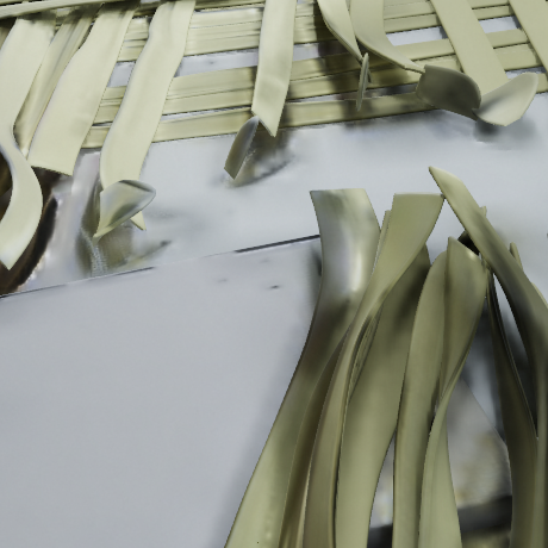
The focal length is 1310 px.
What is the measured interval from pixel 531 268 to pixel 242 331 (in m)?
0.144

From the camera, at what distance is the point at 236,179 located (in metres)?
0.706

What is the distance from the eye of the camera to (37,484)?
482mm

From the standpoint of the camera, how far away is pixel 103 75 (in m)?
0.821

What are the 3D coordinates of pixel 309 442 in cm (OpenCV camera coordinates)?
(1.2, 6.0, 46.0)

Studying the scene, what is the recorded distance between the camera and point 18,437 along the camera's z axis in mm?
507

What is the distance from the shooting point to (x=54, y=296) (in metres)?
0.594

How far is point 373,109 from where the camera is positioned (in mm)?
757

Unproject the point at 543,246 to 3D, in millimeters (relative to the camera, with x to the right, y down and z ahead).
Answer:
(129, -13, 620)

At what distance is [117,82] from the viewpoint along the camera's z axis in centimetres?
82.9

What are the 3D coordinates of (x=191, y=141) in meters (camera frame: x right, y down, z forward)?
(-0.046, -0.074, 0.750)

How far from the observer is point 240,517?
0.436 metres

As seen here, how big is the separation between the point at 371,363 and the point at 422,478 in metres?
0.082

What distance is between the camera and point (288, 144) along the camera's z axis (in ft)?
2.415

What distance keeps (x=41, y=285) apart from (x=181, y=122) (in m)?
0.170
